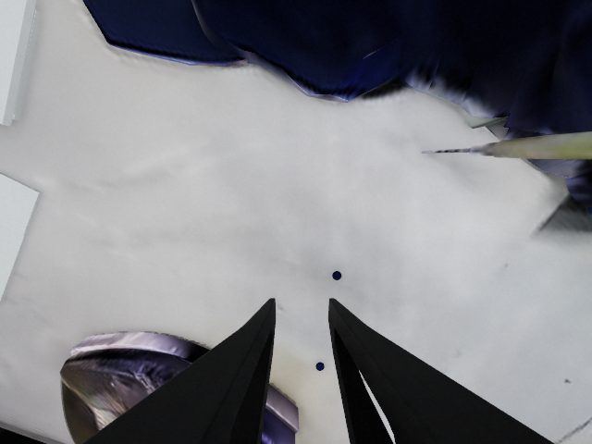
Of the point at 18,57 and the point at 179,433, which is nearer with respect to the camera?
the point at 179,433

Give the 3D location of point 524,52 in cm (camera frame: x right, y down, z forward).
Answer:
(12.7, -9.5, 9.8)

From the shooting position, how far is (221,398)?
34 millimetres

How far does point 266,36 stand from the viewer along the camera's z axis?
112 millimetres

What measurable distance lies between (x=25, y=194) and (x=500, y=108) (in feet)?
1.226

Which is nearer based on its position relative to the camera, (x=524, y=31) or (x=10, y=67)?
(x=524, y=31)

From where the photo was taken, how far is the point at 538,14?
0.272ft

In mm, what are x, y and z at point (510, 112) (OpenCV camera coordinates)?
(151, -77, 123)

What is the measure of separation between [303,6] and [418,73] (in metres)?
0.096

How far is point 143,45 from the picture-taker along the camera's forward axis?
0.426ft

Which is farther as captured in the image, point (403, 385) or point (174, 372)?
point (174, 372)

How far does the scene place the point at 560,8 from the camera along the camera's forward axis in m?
0.078

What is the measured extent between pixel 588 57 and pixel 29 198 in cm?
36.5

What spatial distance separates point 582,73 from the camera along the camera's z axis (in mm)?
87

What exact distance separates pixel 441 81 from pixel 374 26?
0.232ft

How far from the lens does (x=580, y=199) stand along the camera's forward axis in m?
0.167

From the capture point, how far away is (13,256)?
0.495 ft
